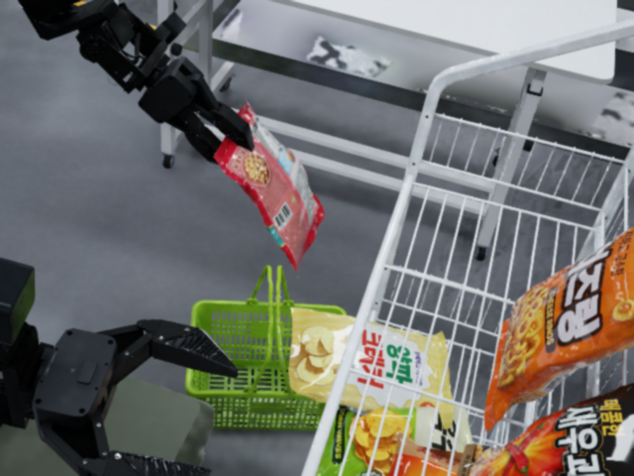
(1) What's the range from the camera to the point at (x=61, y=112)? Tell me briefly.
Solution: The camera is 258 cm from the point at (x=61, y=112).
(2) What's the range from the camera to the snack rack at (x=597, y=230)? Tell me briefly.
Solution: The camera is 102 cm from the snack rack at (x=597, y=230).
(3) What's the range from the camera to the orange snack bag at (x=580, y=314)? Tell me briefly.
Solution: The camera is 73 cm from the orange snack bag at (x=580, y=314).
